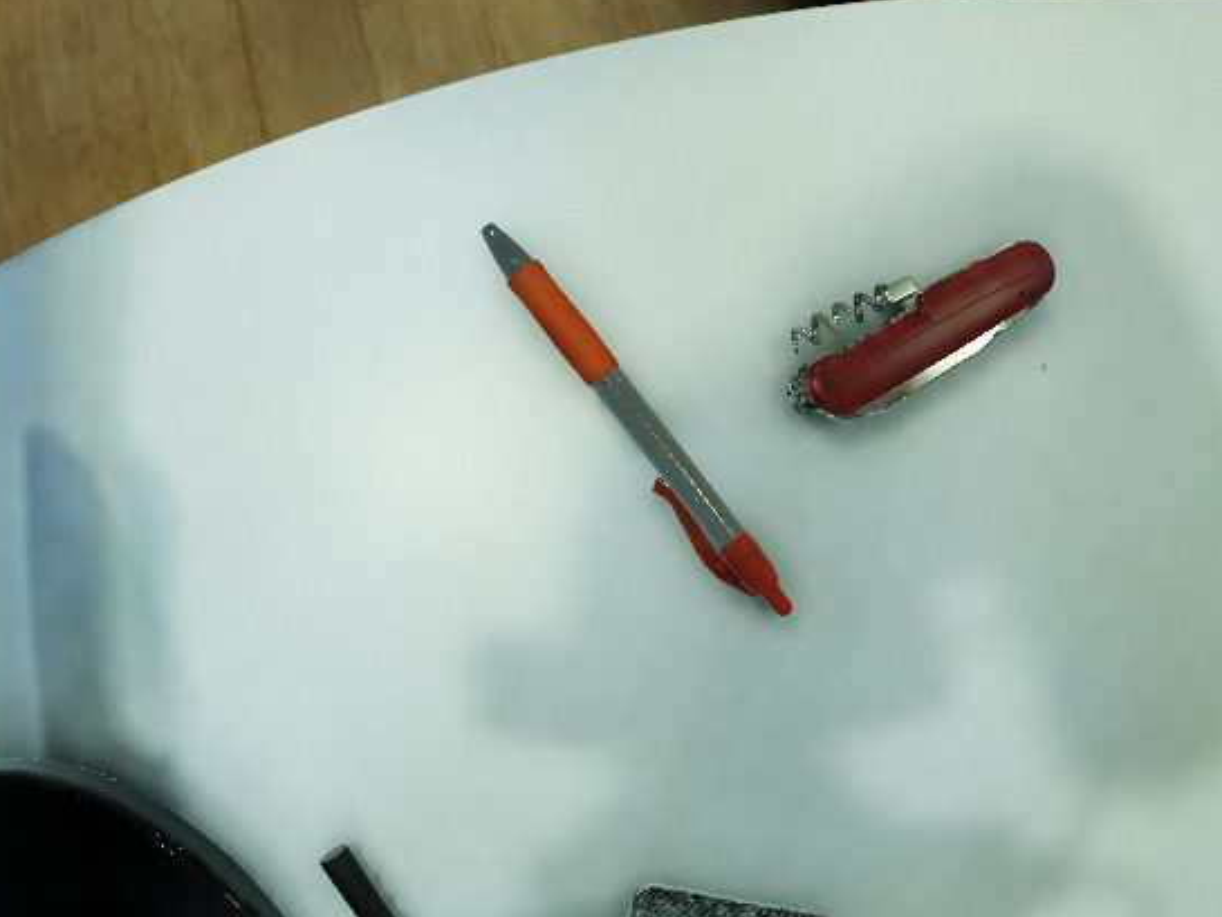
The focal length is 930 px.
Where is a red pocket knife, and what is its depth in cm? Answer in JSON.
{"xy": [967, 310], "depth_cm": 25.5}
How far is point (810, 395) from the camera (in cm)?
25.7
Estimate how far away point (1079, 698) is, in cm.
30.4
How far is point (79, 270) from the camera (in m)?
0.234
